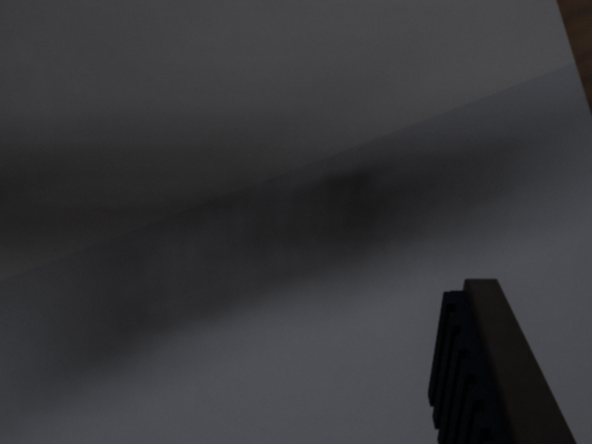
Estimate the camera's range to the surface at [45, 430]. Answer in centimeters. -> The camera is 20.2 centimeters from the surface at [45, 430].
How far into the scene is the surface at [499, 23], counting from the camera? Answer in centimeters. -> 12.7 centimeters.
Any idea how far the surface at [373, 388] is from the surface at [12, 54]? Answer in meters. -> About 0.115 meters.
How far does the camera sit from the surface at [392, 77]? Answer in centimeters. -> 13.3 centimeters.
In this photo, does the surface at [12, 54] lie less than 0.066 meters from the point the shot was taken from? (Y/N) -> N
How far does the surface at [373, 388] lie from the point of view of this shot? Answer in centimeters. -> Estimated at 20.1 centimeters.
